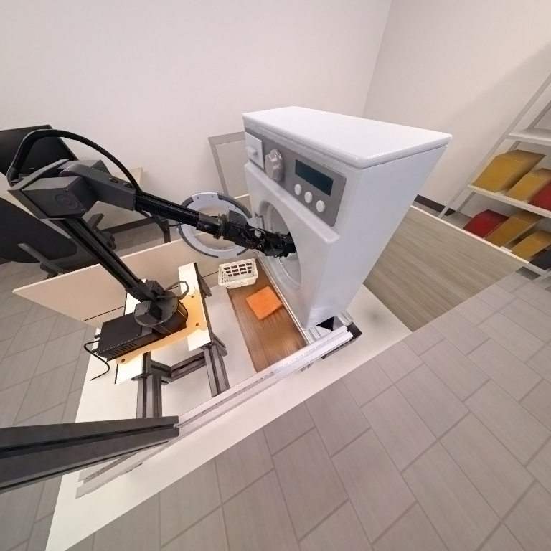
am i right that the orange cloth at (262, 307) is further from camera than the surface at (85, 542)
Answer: No.
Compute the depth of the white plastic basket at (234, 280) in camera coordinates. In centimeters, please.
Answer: Around 68.4cm.
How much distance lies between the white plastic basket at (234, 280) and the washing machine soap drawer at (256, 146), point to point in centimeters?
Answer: Roughly 46.2cm.
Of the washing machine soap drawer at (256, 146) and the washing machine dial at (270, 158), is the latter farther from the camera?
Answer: No.
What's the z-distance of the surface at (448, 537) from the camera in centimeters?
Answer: 76.9cm, roughly.
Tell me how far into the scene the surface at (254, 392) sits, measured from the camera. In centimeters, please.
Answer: Estimated at 41.2cm.
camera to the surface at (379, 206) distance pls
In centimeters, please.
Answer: Its depth is about 22.4cm.
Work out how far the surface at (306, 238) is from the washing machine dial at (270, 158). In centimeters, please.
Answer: Estimated: 15.3cm.
